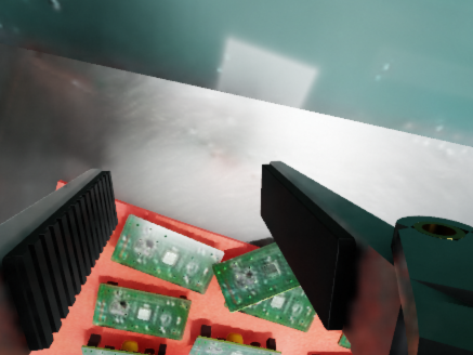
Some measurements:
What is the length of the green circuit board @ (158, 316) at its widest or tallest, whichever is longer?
Approximately 56 mm
